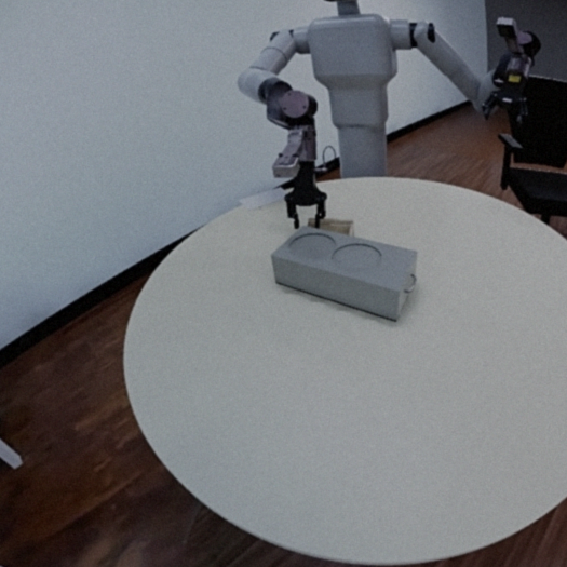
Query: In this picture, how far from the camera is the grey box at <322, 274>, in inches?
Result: 24.4
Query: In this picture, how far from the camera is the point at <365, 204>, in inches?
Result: 36.6
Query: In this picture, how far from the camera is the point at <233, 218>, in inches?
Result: 38.0
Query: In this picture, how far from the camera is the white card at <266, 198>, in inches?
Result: 41.1
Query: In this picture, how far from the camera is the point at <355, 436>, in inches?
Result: 16.9
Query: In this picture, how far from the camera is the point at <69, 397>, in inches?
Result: 57.1
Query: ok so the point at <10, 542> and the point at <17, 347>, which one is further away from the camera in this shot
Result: point at <17, 347>
